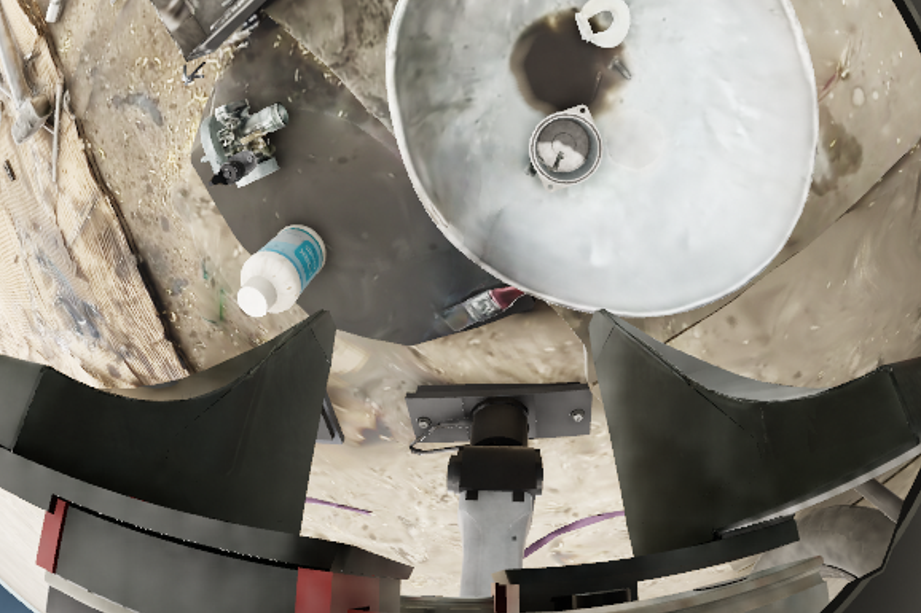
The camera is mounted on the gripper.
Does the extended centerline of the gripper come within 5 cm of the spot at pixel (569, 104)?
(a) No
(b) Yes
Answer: a
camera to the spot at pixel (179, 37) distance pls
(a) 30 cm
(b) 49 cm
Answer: a
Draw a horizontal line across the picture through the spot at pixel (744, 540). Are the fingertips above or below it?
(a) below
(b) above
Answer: b
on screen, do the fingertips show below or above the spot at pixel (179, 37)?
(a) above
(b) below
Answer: b
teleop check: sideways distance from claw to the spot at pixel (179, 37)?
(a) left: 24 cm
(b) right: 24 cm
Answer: a
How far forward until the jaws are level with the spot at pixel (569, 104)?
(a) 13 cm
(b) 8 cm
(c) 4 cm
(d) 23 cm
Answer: d
